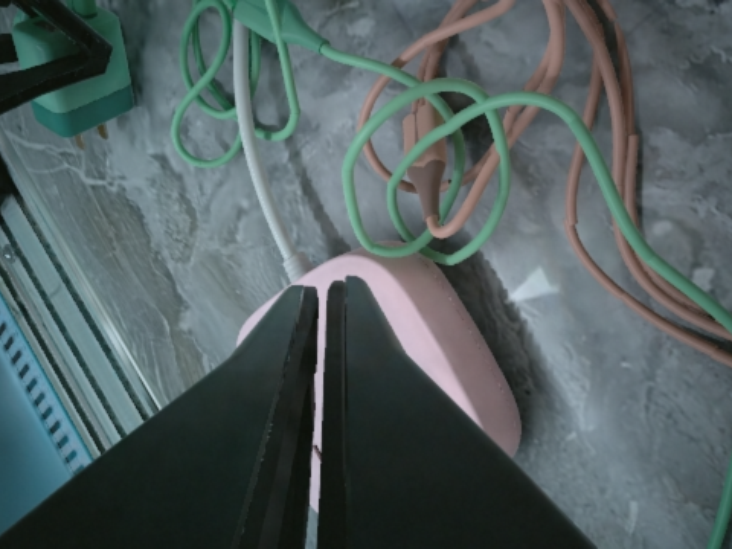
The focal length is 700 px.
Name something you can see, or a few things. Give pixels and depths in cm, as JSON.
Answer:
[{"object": "orange charging cable", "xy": [621, 159], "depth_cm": 20.9}, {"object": "white power strip cord", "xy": [240, 40], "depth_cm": 26.5}, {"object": "green charging cable", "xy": [292, 19], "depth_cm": 23.6}]

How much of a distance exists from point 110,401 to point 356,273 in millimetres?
235

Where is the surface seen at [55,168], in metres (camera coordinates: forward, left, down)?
(0.384, 0.172, -0.059)

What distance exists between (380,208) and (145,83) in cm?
13.9

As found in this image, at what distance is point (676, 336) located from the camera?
0.215 meters

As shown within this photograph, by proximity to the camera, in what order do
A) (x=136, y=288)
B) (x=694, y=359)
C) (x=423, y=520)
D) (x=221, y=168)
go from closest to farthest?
(x=423, y=520), (x=694, y=359), (x=221, y=168), (x=136, y=288)

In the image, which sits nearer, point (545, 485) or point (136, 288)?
point (545, 485)

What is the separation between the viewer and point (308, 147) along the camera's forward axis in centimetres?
28.0

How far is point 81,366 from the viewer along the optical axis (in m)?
0.423

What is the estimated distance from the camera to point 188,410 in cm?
6.7

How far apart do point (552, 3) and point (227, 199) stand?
179 millimetres

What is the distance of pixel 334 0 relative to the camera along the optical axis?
0.843 feet

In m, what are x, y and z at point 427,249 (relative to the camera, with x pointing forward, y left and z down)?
(0.250, -0.022, -0.009)

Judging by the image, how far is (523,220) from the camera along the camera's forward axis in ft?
0.775

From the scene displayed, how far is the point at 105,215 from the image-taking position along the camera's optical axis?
36.7 cm

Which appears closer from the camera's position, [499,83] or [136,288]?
[499,83]

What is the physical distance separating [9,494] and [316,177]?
40.2 cm

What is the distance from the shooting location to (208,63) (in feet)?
0.983
